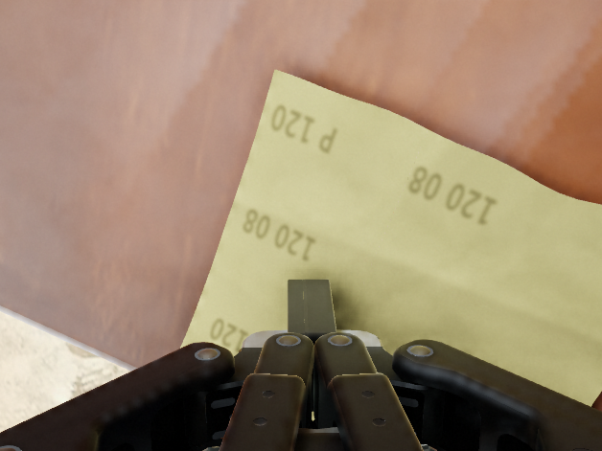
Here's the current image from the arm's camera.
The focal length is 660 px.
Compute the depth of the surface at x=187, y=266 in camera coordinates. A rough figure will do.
about 22 cm
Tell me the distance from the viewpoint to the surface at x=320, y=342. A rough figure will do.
about 15 cm
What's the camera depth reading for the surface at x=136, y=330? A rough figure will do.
about 24 cm
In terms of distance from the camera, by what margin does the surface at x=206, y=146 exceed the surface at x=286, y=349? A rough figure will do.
about 6 cm
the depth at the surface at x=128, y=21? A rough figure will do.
about 20 cm
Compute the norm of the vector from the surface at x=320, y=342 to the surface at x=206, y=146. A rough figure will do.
about 8 cm
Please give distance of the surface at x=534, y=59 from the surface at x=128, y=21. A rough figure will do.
about 12 cm
